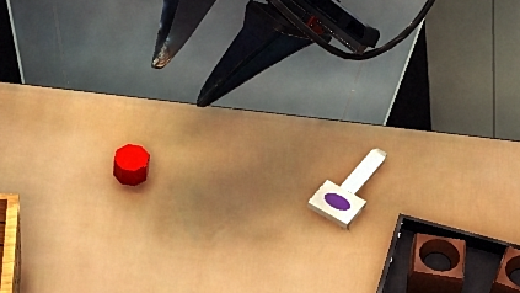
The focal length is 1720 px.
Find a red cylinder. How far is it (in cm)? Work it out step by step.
Pixel: (135, 174)
Edge pixels: (129, 184), (133, 145)
Size in the image = √((133 - 129)² + (184 - 145)²) = 39 px
True size ≈ 2.4 cm
Distance from the camera = focal length · true size / size in the image = 1720 · 2.4 / 39 = 105.8 cm
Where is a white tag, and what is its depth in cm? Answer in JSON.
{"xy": [338, 198], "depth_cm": 102.6}
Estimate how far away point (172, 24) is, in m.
1.011
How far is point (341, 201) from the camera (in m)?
1.025
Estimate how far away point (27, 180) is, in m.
1.025
